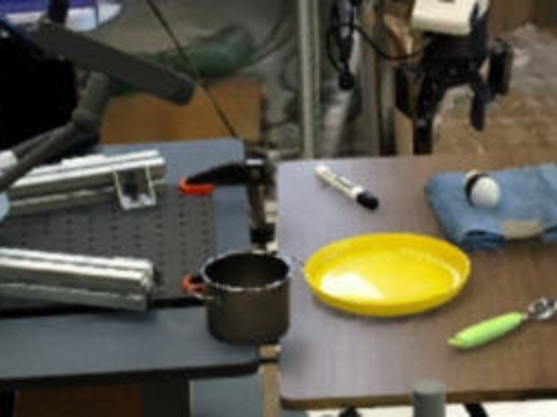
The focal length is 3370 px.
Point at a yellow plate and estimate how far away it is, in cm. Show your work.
Pixel: (365, 289)
Endpoints: (305, 275), (466, 275)
Size in pixels = 466 - 305 = 161 px
Real size ≈ 17.9 cm
Distance from the camera = focal length × real size / size in pixels = 3370 × 17.9 / 161 = 374.7 cm
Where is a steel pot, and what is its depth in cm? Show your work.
Pixel: (261, 311)
Endpoints: (205, 298), (290, 298)
Size in pixels = 290 - 205 = 85 px
Real size ≈ 9.2 cm
Distance from the camera = focal length × real size / size in pixels = 3370 × 9.2 / 85 = 364.8 cm
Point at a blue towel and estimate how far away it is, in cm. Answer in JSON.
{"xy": [555, 212], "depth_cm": 385.5}
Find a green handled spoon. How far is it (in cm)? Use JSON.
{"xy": [461, 341], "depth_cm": 359.3}
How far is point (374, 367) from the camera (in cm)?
357.2
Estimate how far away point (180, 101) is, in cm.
322.1
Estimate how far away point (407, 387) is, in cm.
352.9
